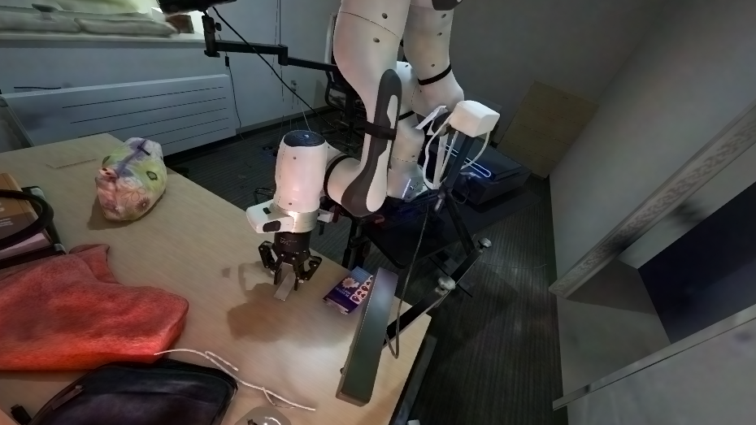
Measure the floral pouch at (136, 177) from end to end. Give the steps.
Physical size ~ 17.2 cm
Edges: (96, 187), (166, 171)
Apparent size = sqrt((166 - 96)**2 + (187 - 171)**2) = 72 px
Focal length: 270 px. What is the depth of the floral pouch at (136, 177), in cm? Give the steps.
Depth = focal length * physical size / apparent size = 270 * 17.2 / 72 = 64.5 cm
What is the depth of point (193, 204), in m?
0.777
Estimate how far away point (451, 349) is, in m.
1.514
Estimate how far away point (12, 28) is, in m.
1.196
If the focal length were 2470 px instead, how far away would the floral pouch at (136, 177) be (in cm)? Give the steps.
Depth = focal length * physical size / apparent size = 2470 * 17.2 / 72 = 590.1 cm
